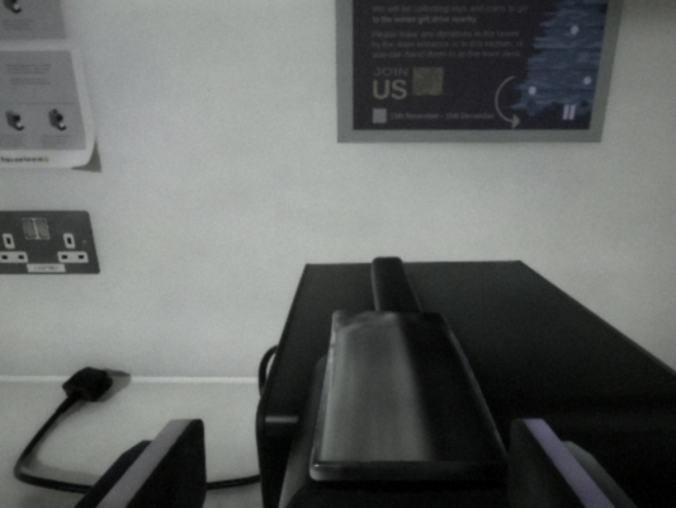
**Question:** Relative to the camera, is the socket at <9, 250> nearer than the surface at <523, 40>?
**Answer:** no

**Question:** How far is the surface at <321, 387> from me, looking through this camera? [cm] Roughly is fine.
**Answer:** ~15 centimeters

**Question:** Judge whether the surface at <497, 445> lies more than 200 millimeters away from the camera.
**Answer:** no

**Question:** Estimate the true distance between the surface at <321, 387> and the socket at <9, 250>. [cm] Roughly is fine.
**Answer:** ~59 centimeters

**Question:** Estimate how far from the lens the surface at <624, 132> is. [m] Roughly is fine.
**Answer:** ~0.46 meters

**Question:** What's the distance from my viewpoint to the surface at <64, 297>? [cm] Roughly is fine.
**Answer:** ~56 centimeters

